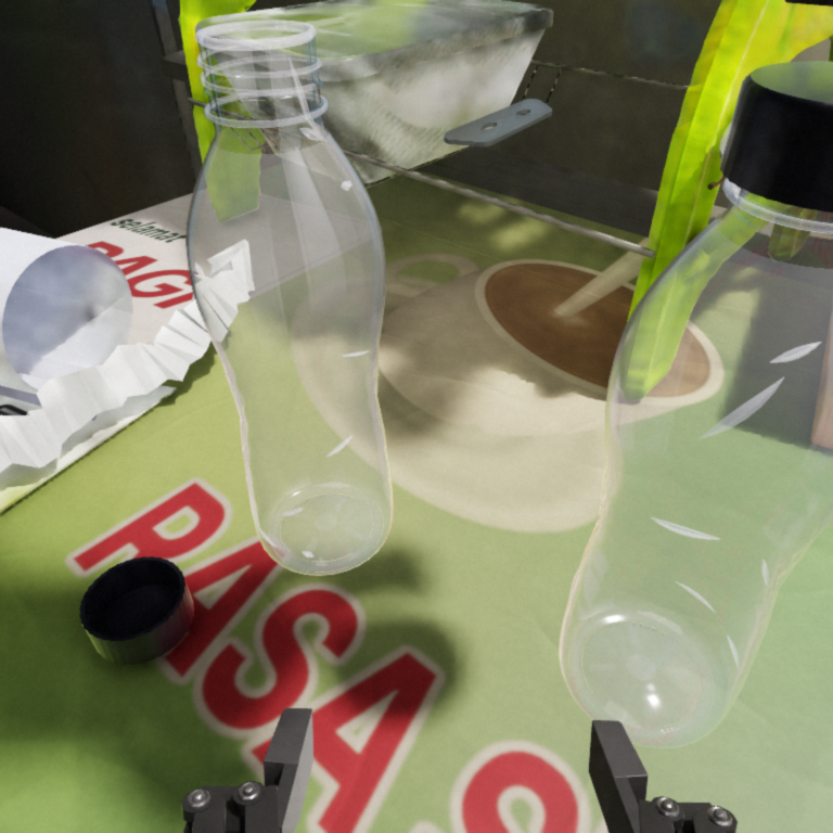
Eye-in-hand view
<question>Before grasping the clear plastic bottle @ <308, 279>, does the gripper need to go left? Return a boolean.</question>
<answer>true</answer>
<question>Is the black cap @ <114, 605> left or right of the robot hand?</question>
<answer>left</answer>
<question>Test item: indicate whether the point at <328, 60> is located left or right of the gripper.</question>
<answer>left</answer>
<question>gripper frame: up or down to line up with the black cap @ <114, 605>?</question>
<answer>down</answer>
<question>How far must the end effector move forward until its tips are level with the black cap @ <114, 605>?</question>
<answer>11.1 cm</answer>
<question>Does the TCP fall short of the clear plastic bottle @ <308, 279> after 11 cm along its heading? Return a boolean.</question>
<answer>false</answer>
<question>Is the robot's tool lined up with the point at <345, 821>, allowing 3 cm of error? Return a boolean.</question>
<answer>false</answer>
